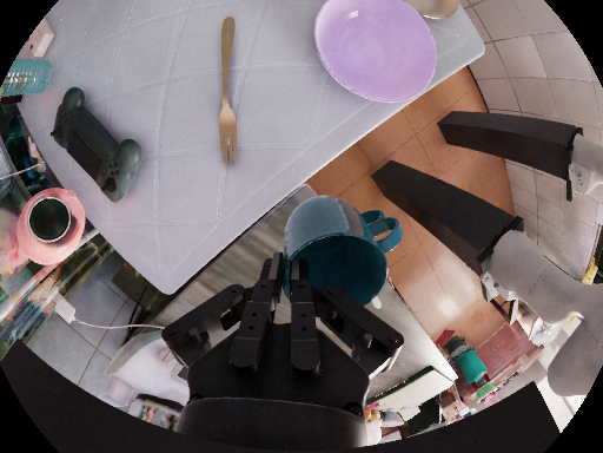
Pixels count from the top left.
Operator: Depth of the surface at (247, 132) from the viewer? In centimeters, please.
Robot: 28.3 cm
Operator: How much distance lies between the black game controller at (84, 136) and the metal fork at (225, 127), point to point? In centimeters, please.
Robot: 24.2 cm
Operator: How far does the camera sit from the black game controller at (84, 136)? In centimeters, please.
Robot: 21.9 cm
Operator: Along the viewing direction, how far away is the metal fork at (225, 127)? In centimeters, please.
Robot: 27.5 cm
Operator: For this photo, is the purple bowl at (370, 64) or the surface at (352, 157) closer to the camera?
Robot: the purple bowl at (370, 64)
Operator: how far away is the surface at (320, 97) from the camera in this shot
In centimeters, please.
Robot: 26.9 cm
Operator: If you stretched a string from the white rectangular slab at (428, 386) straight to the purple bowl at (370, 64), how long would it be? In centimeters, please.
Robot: 104.4 cm
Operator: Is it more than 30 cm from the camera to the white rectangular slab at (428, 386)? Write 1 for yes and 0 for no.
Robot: 1
